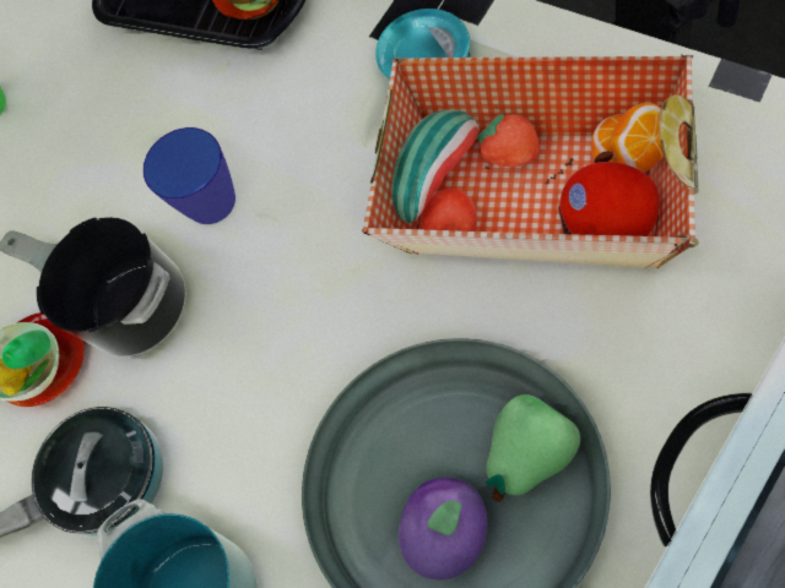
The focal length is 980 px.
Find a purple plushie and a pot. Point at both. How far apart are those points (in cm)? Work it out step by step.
Purple plushie: at (454, 537), depth ≈ 74.2 cm
Pot: at (92, 272), depth ≈ 94.9 cm
Offset in the image plane ≈ 39.7 cm
Depth offset = 94.9 - 74.2 = 20.7 cm
Distance = sqrt(offset in the image plane^2 + depth offset^2) = sqrt(39.7^2 + 20.7^2) = 44.8 cm
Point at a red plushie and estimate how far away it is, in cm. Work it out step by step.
Position in the image: (632, 197)
Opposite edges: (562, 192), (658, 194)
Apparent size = sqrt((658 - 562)^2 + (194 - 192)^2) = 96 px
True size ≈ 8.1 cm
Distance = focal length * true size / apparent size = 980 * 8.1 / 96 = 82.7 cm
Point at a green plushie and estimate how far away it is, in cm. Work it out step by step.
Position in the image: (526, 437)
Opposite edges: (493, 498), (554, 409)
Apparent size = sqrt((554 - 493)^2 + (498 - 409)^2) = 108 px
True size ≈ 8.7 cm
Distance = focal length * true size / apparent size = 980 * 8.7 / 108 = 78.9 cm
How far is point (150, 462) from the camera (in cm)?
85.0
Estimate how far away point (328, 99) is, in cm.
101.2
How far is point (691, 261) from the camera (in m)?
0.863
